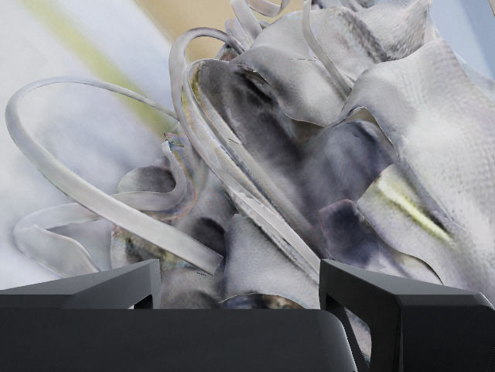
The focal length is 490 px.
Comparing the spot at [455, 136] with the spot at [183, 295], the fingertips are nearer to the spot at [183, 295].
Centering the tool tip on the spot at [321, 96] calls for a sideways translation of 5.1 cm right.
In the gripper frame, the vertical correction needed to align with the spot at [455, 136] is 2.4 cm up.
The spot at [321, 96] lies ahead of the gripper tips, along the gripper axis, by 17.4 cm.
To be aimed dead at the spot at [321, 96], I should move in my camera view up.
